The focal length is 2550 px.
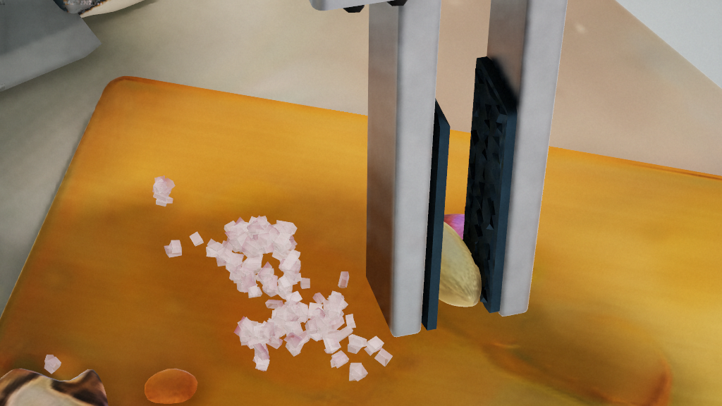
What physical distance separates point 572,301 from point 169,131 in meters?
0.115

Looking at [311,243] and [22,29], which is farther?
[22,29]

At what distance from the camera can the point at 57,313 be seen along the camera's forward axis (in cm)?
59.7

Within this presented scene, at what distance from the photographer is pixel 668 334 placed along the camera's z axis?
594 mm

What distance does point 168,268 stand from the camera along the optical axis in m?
0.609

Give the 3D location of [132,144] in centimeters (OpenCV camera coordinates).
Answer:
(-5.8, -1.5, 64.1)

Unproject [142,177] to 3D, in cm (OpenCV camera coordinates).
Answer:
(-5.4, -0.6, 63.2)

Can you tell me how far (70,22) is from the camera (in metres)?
0.689

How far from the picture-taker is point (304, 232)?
61.8cm

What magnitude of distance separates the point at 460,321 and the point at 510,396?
0.086 feet

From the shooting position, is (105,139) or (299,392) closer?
(299,392)

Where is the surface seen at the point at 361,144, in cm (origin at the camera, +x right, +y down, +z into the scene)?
(0.0, -1.5, 64.2)

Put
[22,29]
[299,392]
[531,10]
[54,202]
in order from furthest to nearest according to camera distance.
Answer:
[22,29] → [54,202] → [299,392] → [531,10]

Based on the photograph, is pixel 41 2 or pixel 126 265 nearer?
pixel 126 265

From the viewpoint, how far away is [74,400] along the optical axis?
0.569m

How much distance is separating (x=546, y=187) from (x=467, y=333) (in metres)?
0.055

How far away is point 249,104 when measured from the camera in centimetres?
65.3

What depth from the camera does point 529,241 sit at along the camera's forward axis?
504mm

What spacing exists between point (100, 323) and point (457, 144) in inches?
4.19

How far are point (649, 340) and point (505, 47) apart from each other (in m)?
0.131

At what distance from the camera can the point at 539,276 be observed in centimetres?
60.7

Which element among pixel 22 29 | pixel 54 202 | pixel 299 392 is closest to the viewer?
pixel 299 392

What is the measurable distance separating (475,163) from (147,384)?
11.2 centimetres
